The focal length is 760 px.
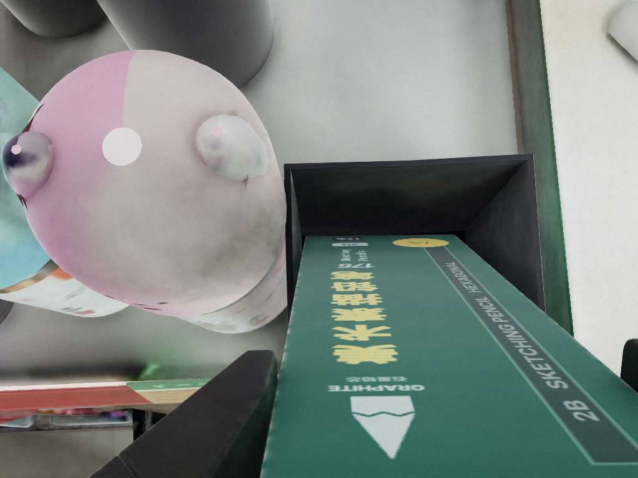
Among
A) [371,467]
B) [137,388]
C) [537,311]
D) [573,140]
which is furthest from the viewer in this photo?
[137,388]

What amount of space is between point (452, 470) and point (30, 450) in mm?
1730

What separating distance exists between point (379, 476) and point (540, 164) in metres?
0.235

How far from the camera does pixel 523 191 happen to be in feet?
0.717

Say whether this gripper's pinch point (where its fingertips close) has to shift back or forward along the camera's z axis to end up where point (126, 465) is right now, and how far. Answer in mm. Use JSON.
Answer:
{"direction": "back", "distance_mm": 36}

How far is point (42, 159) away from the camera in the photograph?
15.3 centimetres

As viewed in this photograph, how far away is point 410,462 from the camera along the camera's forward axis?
3.23 inches

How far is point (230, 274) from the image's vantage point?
0.176 m

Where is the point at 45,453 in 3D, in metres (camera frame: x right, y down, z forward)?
(-0.587, 0.461, 1.629)

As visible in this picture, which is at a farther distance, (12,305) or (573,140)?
(12,305)

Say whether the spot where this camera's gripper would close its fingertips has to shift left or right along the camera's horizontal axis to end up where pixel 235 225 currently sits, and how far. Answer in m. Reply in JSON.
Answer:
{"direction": "left", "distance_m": 0.035}

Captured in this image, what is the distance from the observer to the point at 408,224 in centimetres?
29.9

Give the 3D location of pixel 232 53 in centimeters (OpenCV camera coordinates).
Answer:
(-3.3, -7.2, 29.4)

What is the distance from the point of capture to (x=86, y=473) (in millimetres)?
1621

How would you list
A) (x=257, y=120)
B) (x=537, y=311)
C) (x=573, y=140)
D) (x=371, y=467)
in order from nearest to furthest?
1. (x=371, y=467)
2. (x=537, y=311)
3. (x=257, y=120)
4. (x=573, y=140)

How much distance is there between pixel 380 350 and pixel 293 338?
0.054ft

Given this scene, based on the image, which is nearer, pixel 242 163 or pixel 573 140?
pixel 242 163

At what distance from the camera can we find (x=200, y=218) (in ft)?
0.512

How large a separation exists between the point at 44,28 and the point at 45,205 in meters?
0.197

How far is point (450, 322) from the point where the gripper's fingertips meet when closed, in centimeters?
3.0

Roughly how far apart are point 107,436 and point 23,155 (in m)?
1.596

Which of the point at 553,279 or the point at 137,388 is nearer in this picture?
the point at 553,279

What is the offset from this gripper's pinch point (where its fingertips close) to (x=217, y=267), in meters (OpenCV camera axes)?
(-0.039, -0.014, 0.056)

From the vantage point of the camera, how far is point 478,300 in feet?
0.512

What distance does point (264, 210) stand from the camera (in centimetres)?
17.1

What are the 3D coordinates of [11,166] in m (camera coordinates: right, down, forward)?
(-0.061, -0.014, 0.151)
